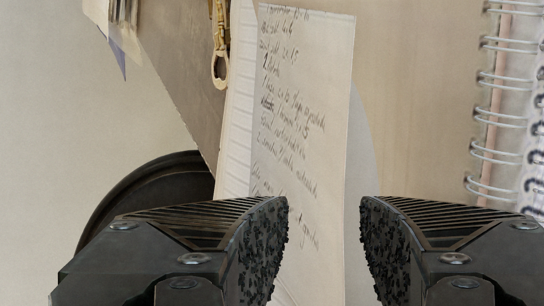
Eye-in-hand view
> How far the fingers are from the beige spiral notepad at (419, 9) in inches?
Roughly 2.6 in
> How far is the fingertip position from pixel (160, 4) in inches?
Roughly 17.1 in
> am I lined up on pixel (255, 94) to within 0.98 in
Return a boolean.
False
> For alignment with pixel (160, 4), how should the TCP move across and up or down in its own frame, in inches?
Left 5.1 in; up 2.8 in
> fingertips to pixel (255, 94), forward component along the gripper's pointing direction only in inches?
Roughly 5.9 in
